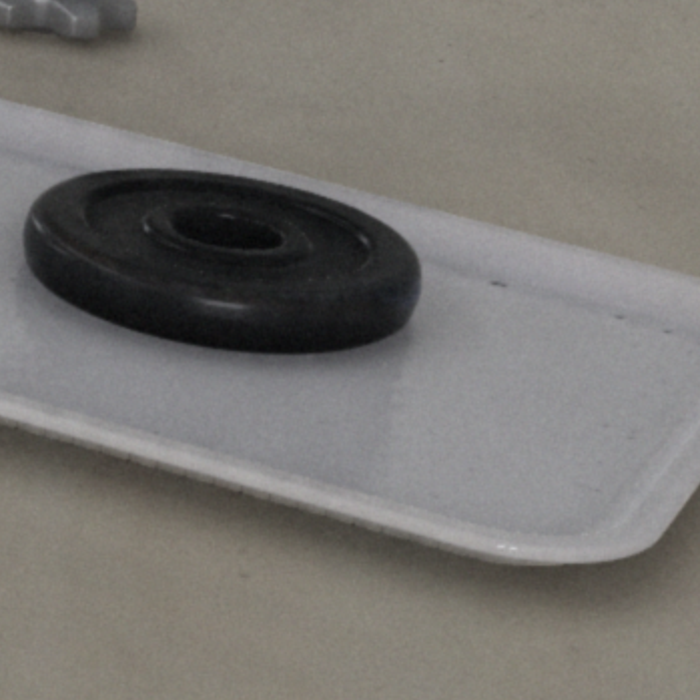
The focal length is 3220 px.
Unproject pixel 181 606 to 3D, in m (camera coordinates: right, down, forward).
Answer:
(-0.031, 0.047, 0.591)

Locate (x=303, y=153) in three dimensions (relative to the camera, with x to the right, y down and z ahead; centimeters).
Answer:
(-1.3, -5.4, 88.3)

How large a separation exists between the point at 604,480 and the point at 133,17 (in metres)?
0.341

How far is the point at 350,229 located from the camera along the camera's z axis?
0.765 metres

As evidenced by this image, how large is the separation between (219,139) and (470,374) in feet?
0.601

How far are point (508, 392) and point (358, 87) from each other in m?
0.260

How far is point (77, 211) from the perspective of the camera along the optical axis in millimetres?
740

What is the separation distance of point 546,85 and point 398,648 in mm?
433

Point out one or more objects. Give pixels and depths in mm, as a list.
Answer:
- white tray (464, 436): 685 mm
- black plate (179, 235): 736 mm

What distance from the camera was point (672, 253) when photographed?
2.792 feet

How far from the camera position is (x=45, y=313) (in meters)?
0.714

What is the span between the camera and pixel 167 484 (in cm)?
64.5

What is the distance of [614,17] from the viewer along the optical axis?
1.100m

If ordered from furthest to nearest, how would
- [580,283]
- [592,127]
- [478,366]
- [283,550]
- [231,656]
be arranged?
[592,127] > [580,283] > [478,366] > [283,550] > [231,656]

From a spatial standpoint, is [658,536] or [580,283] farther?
[580,283]

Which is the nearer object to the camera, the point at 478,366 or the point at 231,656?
the point at 231,656

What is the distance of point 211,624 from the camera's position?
58.6 cm

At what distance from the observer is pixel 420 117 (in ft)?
3.077
